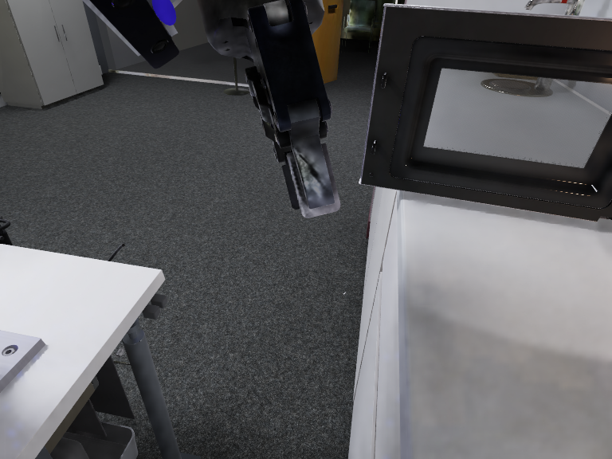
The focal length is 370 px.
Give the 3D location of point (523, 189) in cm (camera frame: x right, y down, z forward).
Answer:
(30.3, -5.6, 51.5)

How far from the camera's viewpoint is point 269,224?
2.113m

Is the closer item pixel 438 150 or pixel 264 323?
pixel 438 150

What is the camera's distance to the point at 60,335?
0.515 meters

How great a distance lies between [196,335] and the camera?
144.6cm

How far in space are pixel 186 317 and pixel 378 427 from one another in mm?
1205

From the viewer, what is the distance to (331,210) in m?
0.201

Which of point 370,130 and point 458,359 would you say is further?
point 370,130

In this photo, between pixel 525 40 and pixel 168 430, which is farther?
pixel 168 430

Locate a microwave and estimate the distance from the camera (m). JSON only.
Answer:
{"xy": [478, 111], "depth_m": 0.489}

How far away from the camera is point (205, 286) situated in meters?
1.674

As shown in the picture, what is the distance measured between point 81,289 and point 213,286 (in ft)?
3.609

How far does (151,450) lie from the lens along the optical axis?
1095 millimetres

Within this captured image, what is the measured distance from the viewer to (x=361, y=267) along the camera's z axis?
1.831 m

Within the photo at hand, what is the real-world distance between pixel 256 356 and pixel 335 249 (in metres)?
0.761

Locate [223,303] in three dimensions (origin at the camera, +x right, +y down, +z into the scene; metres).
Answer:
(-0.356, 0.319, 1.594)

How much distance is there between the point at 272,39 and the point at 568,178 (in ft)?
1.655

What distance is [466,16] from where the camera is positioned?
1.397ft
